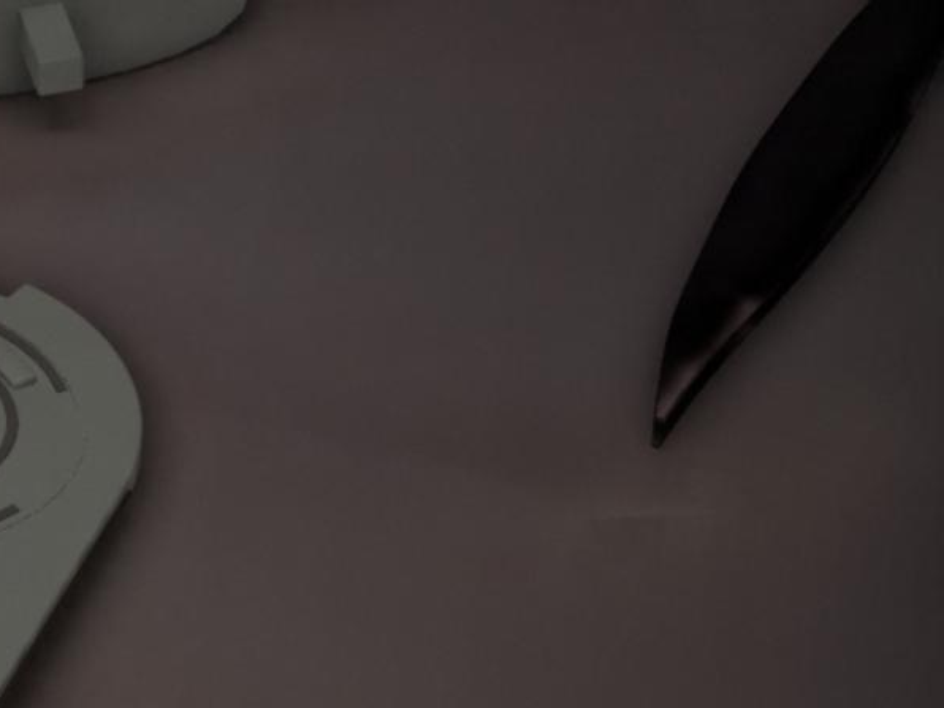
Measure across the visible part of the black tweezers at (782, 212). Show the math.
True span ≈ 1.4 cm
Edges: (736, 179), (826, 244)
Apparent span = √((826 - 736)² + (244 - 179)²) = 111 px
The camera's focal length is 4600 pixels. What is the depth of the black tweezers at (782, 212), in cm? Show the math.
Depth = focal length × true span / apparent span = 4600 × 1.4 / 111 = 58.0 cm
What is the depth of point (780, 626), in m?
0.541
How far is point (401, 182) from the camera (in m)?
0.585
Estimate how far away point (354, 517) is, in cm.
55.0
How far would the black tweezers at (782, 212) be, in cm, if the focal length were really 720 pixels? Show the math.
Depth = focal length × true span / apparent span = 720 × 1.4 / 111 = 9.1 cm
